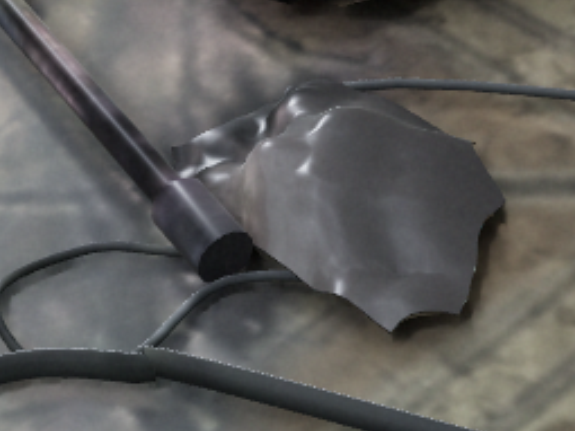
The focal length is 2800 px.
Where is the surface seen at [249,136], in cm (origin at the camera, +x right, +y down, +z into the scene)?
(-1.2, -2.5, 89.7)

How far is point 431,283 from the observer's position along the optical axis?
84.9cm

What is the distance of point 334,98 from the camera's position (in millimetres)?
904

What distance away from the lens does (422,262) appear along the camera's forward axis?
0.854 m

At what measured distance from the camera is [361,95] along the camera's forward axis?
2.989ft

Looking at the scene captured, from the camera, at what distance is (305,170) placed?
865mm

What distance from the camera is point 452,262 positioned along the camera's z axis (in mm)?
854

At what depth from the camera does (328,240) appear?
854 millimetres

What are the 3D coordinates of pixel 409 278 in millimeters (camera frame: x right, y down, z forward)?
(37, 19, 850)

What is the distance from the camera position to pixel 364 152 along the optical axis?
874mm
